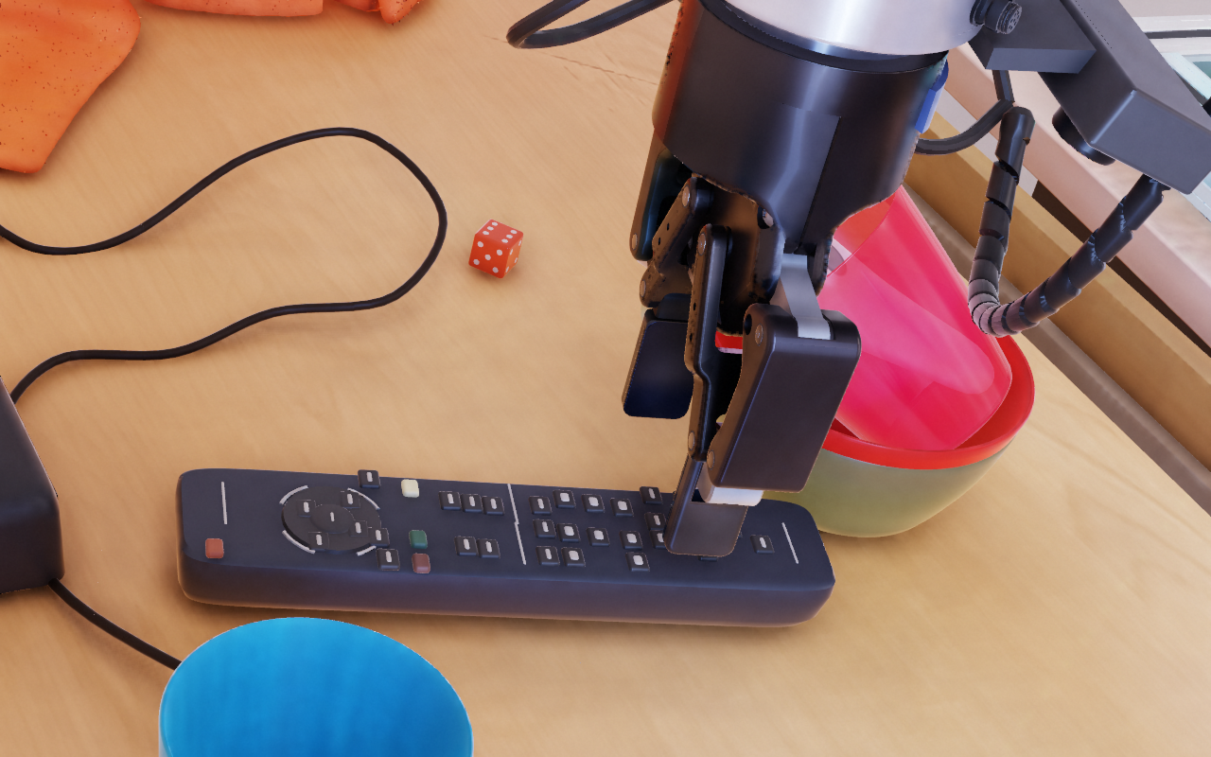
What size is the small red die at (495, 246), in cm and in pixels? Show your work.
Real size ≈ 2.0 cm
Edges: (485, 272), (505, 225)
Size in the image = √((505 - 485)² + (272 - 225)²) = 51 px
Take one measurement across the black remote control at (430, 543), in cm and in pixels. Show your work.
Real size ≈ 20.9 cm
Edges: (175, 533), (828, 559)
Size in the image = √((828 - 175)² + (559 - 533)²) = 654 px
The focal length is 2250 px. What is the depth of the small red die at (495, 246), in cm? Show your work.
Depth = focal length × real size / size in the image = 2250 × 2.0 / 51 = 88.2 cm
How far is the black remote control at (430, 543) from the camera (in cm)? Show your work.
Depth = focal length × real size / size in the image = 2250 × 20.9 / 654 = 71.9 cm
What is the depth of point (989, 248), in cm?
77.7
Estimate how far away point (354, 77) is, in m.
0.97
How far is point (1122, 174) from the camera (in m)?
1.13
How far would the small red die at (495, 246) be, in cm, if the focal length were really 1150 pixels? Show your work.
Depth = focal length × real size / size in the image = 1150 × 2.0 / 51 = 45.1 cm
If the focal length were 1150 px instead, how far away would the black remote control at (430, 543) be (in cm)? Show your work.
Depth = focal length × real size / size in the image = 1150 × 20.9 / 654 = 36.8 cm
